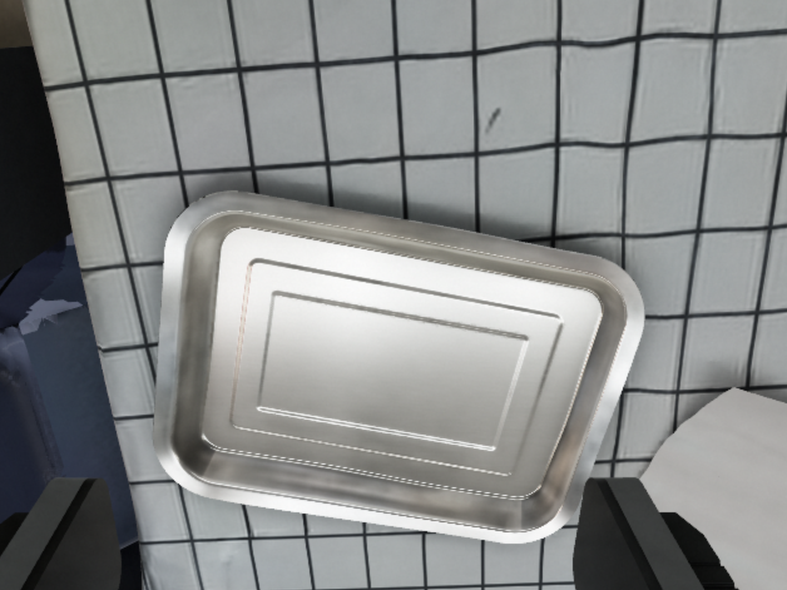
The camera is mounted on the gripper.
Quick check: width of the metal tray, in m? A rough figure will do.
Answer:
approx. 0.26 metres
